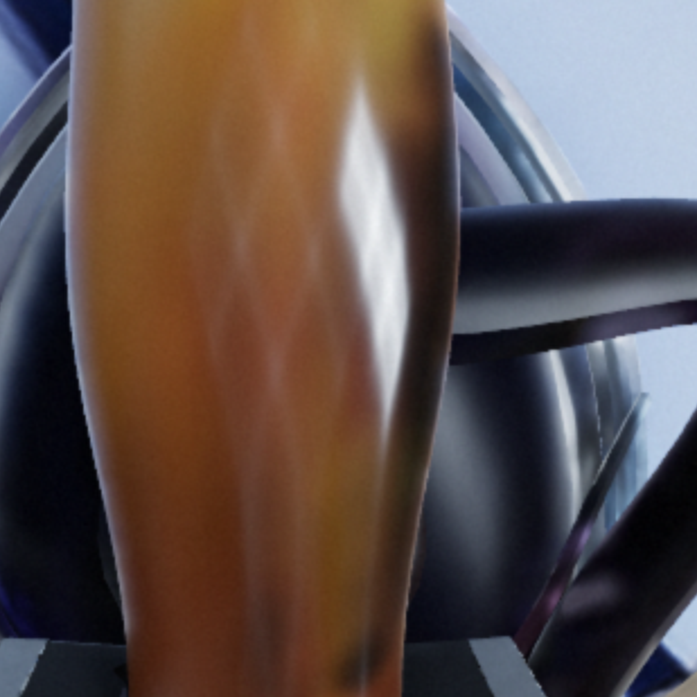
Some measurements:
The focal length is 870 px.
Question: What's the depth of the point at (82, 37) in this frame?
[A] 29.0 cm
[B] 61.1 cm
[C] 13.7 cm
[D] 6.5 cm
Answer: D

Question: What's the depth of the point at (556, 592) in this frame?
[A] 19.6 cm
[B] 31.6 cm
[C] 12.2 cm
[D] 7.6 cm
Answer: C

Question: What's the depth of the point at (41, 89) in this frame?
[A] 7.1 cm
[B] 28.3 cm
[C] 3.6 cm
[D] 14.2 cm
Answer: D

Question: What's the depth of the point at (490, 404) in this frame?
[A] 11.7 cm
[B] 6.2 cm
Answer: A

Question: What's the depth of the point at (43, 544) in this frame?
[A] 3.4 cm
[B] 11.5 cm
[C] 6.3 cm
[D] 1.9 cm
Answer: B

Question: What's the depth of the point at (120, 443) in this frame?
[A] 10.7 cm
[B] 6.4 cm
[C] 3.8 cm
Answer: B

